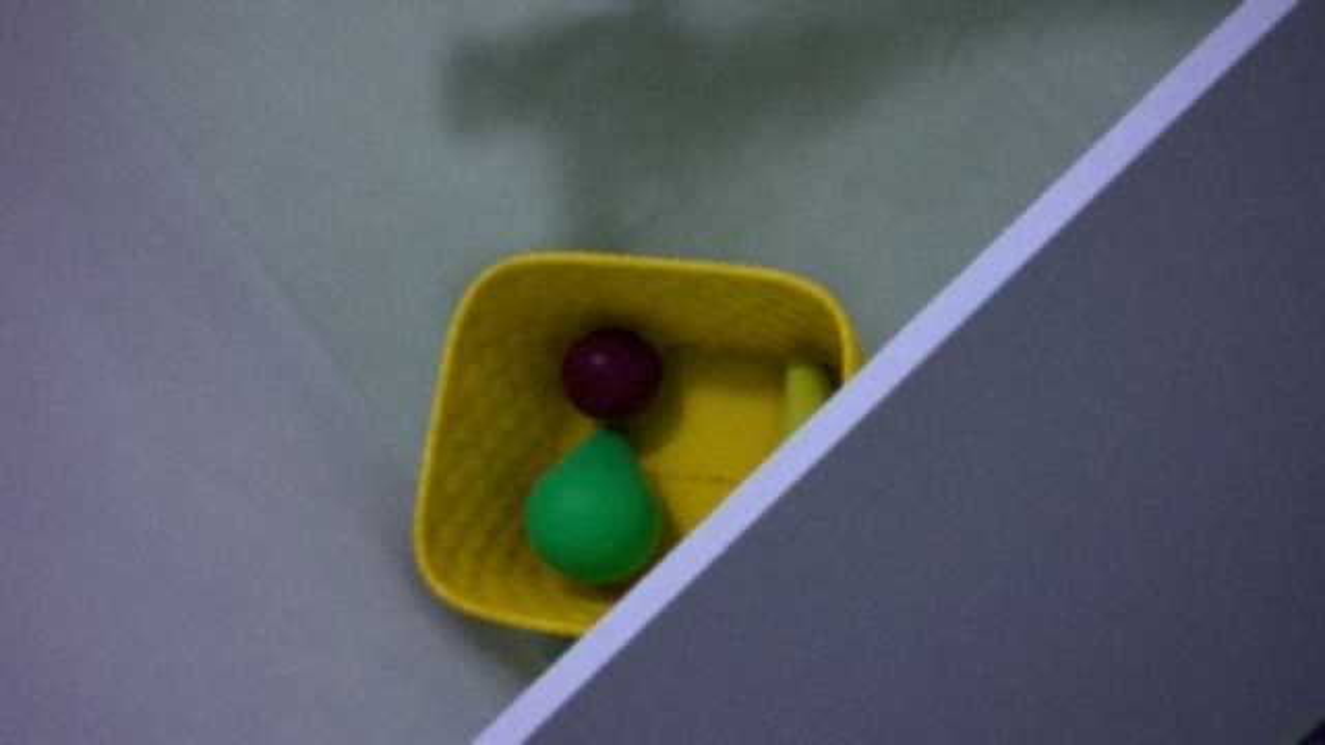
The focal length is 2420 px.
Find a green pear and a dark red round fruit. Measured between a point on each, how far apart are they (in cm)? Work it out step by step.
Green pear: pixel (597, 512), depth ~ 118.3 cm
Dark red round fruit: pixel (617, 388), depth ~ 121.3 cm
Difference in the image plane ~ 6.1 cm
Depth difference = 121.3 - 118.3 = 3.0 cm
Straight-line distance = sqrt(difference in the image plane**2 + depth difference**2) = sqrt(6.1**2 + 3.0**2) = 6.8 cm
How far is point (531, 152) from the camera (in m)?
1.320
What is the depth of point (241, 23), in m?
1.426
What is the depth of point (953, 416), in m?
0.560
